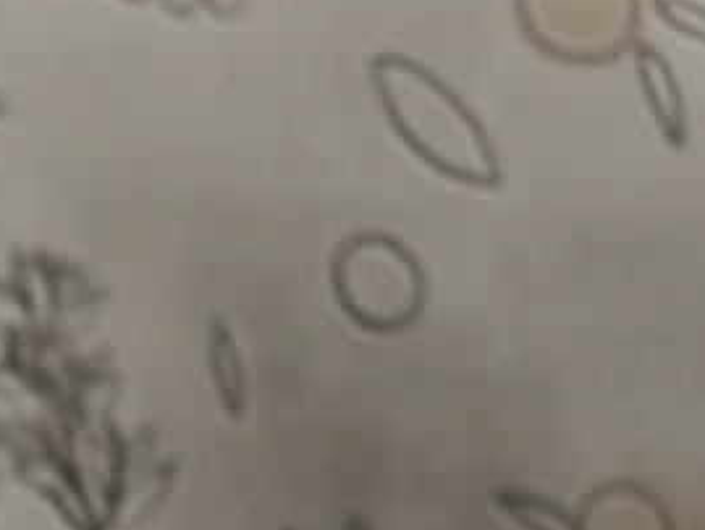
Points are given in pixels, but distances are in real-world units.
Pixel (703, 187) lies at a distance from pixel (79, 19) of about four centimetres.
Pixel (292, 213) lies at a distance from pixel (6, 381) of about two centimetres.
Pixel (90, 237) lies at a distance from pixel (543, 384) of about three centimetres.
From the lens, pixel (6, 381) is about ten centimetres away.
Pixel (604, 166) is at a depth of ten centimetres.
